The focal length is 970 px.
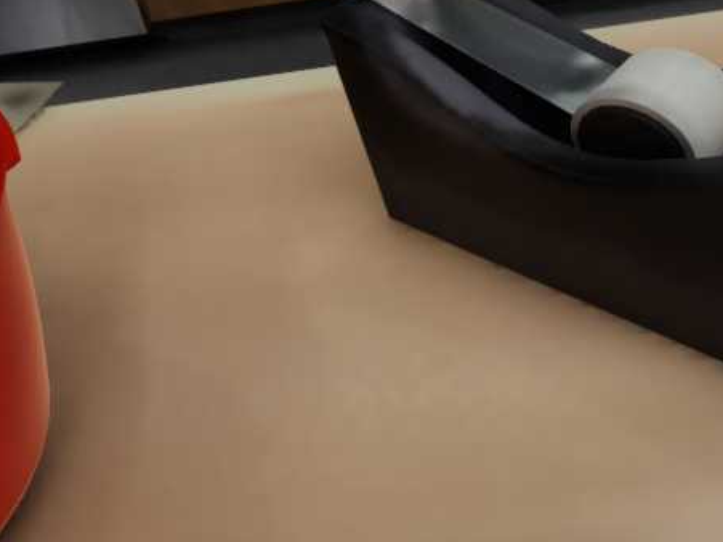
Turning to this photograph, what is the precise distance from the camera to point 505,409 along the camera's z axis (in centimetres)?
22.3

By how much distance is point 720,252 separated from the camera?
20.1 cm

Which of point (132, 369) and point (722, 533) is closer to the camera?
point (722, 533)

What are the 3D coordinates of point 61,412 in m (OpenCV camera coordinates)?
(-0.076, 0.036, 0.247)

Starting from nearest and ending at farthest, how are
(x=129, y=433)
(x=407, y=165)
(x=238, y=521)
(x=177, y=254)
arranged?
(x=238, y=521), (x=129, y=433), (x=407, y=165), (x=177, y=254)

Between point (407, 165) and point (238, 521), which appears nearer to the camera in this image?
point (238, 521)

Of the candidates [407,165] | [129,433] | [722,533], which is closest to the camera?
[722,533]

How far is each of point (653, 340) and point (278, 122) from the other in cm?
15.6

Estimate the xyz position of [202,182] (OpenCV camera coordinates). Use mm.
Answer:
(-51, -29, 313)

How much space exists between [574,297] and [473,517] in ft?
0.220

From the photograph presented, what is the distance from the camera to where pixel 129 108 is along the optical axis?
0.357 m

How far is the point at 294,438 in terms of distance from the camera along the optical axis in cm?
22.8

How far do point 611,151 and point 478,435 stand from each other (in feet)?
0.233

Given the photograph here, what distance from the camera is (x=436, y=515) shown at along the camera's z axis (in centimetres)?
20.5

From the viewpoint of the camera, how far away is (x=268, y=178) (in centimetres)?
30.8

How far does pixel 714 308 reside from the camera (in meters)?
0.212

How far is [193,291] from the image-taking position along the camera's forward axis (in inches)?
10.77

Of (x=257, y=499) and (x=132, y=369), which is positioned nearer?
(x=257, y=499)

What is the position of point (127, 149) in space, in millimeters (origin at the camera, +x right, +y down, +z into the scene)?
(-81, -42, 335)

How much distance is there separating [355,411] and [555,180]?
0.235 feet

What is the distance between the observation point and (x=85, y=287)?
28.3 cm

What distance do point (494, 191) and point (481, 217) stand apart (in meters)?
0.012

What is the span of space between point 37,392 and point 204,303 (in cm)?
6.1
